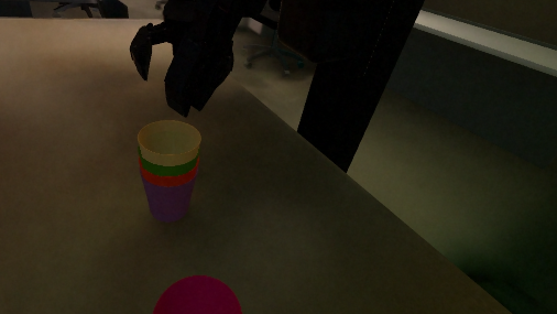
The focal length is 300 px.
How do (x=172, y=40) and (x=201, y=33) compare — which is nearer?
(x=201, y=33)

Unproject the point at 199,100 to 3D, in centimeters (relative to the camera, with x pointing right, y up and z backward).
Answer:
(-10.0, 7.2, -37.4)

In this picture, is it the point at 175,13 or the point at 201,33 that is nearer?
the point at 201,33

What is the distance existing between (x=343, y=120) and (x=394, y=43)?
0.243m

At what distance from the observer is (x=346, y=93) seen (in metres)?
0.854

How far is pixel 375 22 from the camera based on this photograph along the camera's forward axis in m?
0.702

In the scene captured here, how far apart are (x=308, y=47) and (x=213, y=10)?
0.437 m

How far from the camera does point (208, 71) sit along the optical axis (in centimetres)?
35.4

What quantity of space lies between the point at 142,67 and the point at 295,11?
1.285ft

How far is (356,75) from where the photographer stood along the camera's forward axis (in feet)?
2.553

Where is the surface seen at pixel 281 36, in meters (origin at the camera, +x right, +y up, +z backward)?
(0.006, 0.300, -0.745)

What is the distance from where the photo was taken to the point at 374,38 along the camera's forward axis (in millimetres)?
734

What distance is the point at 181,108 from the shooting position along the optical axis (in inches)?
13.20

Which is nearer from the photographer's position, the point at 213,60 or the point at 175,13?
the point at 213,60

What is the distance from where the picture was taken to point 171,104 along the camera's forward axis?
34.2cm

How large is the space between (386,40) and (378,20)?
117mm

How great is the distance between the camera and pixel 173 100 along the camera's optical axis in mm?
333

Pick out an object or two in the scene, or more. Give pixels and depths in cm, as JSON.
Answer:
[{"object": "orange-red cup", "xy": [183, 177], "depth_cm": 37.3}, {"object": "purple cup", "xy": [173, 208], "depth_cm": 40.6}, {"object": "cream cup", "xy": [165, 145], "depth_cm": 41.2}]
